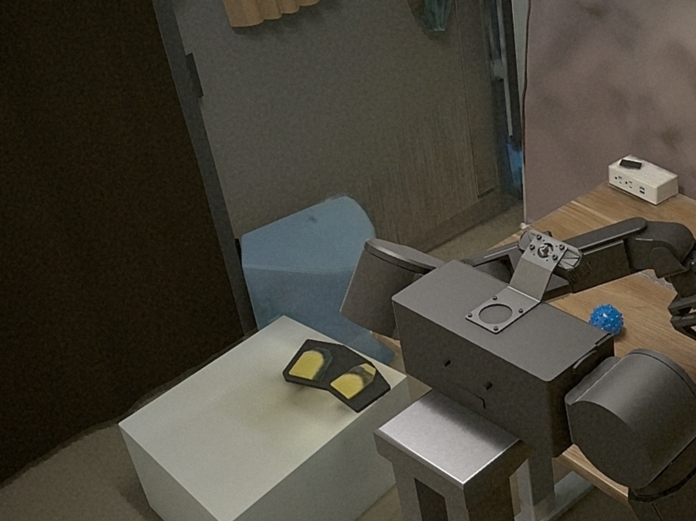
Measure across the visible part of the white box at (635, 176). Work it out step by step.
Actual size ≈ 15.4 cm
Endpoints: (610, 164), (674, 194)
Size in the image = √((674 − 610)² + (194 − 164)²) = 71 px
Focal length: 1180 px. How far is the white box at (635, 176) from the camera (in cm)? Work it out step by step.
Depth = focal length × actual size / size in the image = 1180 × 15.4 / 71 = 255.9 cm
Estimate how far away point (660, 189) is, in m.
2.466
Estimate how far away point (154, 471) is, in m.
2.902
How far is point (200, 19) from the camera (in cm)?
317.3
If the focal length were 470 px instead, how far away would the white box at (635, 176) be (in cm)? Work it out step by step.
Depth = focal length × actual size / size in the image = 470 × 15.4 / 71 = 101.9 cm
